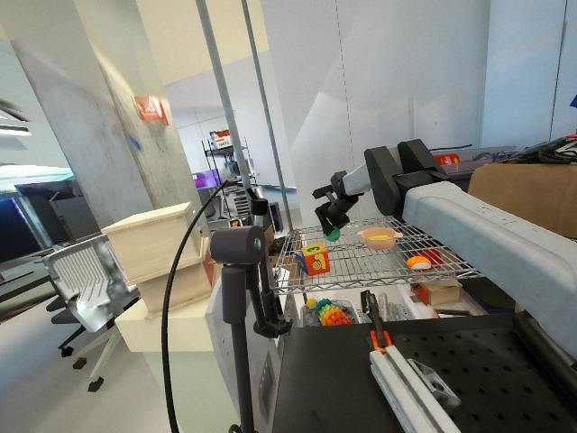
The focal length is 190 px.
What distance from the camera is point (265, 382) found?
22.67 inches

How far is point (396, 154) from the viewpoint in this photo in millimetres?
352

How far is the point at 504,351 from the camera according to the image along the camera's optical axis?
0.28 m

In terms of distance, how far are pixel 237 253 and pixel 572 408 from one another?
406 millimetres

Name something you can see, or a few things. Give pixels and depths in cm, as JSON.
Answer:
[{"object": "orange sushi toy", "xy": [420, 263], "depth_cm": 55.9}, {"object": "colourful cloth cube", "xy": [312, 261], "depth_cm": 62.3}]

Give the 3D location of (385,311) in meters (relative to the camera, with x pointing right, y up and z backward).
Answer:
(0.549, -0.539, -1.084)

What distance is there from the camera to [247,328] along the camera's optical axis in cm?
51.4

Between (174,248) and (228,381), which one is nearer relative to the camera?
(174,248)

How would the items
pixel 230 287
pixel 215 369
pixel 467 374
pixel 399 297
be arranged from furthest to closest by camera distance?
1. pixel 399 297
2. pixel 215 369
3. pixel 467 374
4. pixel 230 287

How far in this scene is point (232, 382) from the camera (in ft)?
1.36

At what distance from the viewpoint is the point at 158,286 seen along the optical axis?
1.333ft

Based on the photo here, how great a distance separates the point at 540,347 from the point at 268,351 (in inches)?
24.08

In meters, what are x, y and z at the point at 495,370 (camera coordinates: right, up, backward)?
(0.280, -0.208, -0.259)

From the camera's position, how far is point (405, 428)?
8.47 inches

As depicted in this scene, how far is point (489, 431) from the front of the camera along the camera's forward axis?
0.685 feet

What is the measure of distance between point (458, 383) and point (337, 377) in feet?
0.52

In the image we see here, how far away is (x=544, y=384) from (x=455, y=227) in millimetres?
232
